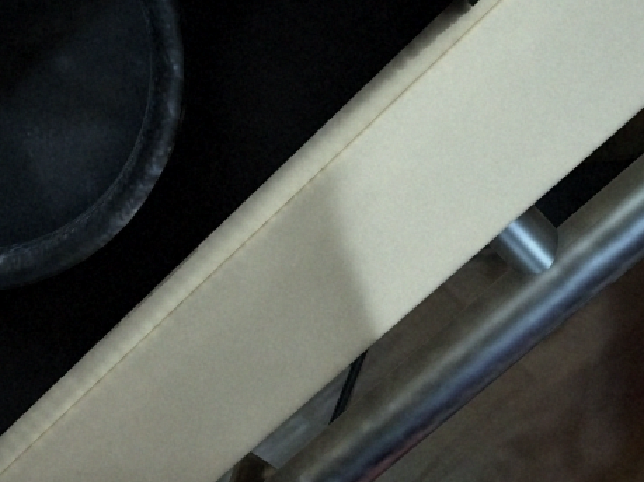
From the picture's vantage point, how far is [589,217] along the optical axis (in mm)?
138

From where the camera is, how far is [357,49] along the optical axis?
0.180 metres

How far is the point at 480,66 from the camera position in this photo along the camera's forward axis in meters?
0.093

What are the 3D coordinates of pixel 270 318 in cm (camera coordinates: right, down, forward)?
(-0.6, 0.9, 10.3)

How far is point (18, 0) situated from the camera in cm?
16.2

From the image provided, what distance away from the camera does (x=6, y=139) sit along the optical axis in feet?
0.555

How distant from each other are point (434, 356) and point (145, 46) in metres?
0.073

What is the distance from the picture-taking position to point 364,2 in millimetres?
177

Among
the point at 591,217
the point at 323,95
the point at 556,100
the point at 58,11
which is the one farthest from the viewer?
the point at 323,95

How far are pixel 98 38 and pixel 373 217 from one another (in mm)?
86

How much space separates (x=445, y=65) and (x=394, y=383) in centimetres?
7.0

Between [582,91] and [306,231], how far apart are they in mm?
32

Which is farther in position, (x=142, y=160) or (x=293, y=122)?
(x=293, y=122)

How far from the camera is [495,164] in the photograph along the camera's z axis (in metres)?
0.095

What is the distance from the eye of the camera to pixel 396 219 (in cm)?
9.8

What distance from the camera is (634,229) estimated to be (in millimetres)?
135

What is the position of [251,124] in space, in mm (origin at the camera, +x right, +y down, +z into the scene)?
(-14, -23, 186)

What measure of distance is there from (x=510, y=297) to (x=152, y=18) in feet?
0.246

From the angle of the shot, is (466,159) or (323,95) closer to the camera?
(466,159)

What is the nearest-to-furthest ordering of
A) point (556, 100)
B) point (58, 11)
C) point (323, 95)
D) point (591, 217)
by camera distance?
point (556, 100) < point (591, 217) < point (58, 11) < point (323, 95)

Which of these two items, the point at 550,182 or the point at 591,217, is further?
the point at 591,217

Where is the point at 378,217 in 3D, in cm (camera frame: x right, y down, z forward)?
(0.6, -0.2, 9.8)
